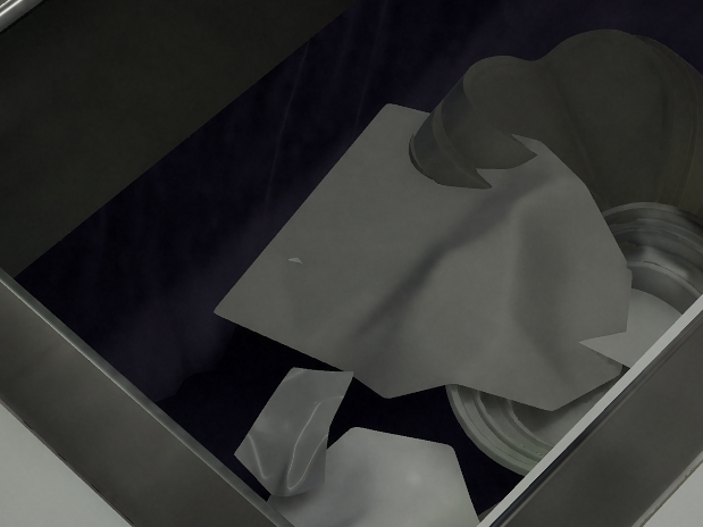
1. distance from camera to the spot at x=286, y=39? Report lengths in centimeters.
Around 44.8 centimetres.
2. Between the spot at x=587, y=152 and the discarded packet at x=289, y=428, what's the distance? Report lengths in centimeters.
Around 14.2 centimetres.
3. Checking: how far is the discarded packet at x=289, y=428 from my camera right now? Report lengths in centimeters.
Around 51.8 centimetres.
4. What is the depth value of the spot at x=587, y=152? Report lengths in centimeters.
Around 57.6 centimetres.
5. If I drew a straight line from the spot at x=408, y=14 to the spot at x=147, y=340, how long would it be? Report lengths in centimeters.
Around 15.9 centimetres.
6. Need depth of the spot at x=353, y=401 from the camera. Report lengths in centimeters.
Around 66.4 centimetres.
